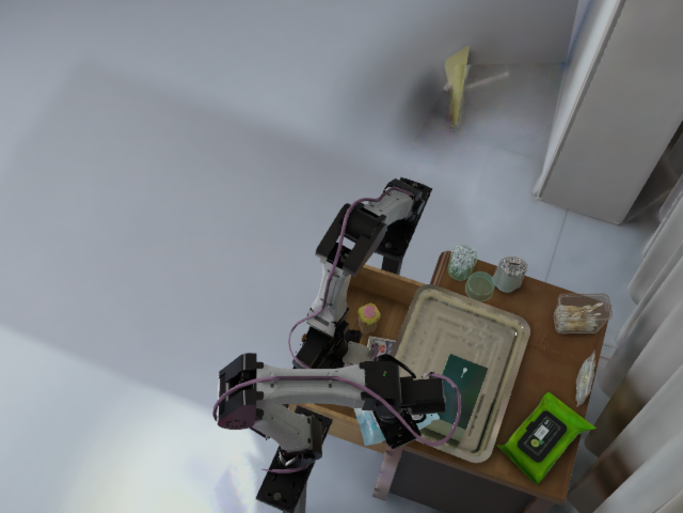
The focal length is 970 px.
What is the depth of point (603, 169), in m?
2.685
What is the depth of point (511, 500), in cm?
214.1
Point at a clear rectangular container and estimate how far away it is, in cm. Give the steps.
Pixel: (577, 302)
Edge pixels: (559, 307), (611, 306)
Span in pixels = sqrt((611 - 559)^2 + (307 - 306)^2) = 52 px
Physical span: about 11.3 cm
Depth = focal length * physical span / span in pixels = 970 * 11.3 / 52 = 210.8 cm
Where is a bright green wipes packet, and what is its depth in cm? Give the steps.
Pixel: (529, 451)
Edge pixels: (527, 417), (562, 453)
Span in pixels = sqrt((562 - 527)^2 + (453 - 417)^2) = 50 px
Physical span: about 9.8 cm
Depth = focal length * physical span / span in pixels = 970 * 9.8 / 50 = 190.1 cm
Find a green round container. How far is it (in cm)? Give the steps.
Pixel: (475, 285)
Edge pixels: (467, 282), (493, 290)
Span in pixels = sqrt((493 - 467)^2 + (290 - 282)^2) = 27 px
Physical span: about 6.0 cm
Depth = focal length * physical span / span in pixels = 970 * 6.0 / 27 = 215.6 cm
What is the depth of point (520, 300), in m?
2.174
